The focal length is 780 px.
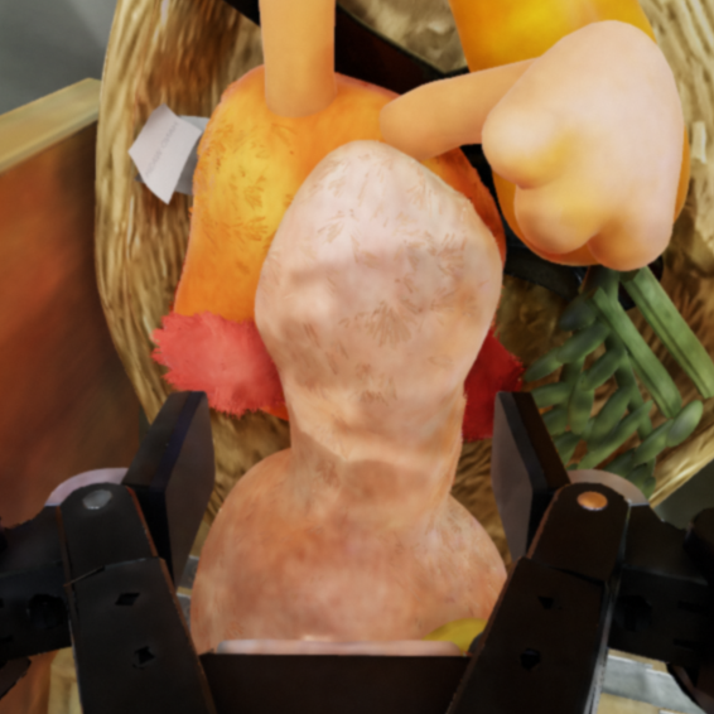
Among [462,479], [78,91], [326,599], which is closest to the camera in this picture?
[326,599]

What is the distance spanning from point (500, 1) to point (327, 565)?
0.116m

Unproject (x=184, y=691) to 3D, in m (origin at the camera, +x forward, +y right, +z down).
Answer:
(0.079, -0.017, 0.033)

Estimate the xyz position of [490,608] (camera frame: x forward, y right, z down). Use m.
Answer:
(0.181, 0.031, 0.058)

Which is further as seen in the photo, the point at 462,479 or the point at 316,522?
the point at 462,479

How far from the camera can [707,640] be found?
0.107 meters

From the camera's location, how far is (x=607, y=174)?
104mm

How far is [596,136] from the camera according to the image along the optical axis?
0.335ft

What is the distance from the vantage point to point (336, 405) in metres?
0.162

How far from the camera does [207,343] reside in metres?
0.178

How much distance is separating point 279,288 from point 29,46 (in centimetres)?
13.9

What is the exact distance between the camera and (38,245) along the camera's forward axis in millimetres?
191

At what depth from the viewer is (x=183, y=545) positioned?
13.9cm

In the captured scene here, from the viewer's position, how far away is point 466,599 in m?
0.177

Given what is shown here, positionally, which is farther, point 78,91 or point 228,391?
point 78,91

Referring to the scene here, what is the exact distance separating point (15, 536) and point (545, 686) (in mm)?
80

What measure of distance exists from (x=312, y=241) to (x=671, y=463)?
118 millimetres
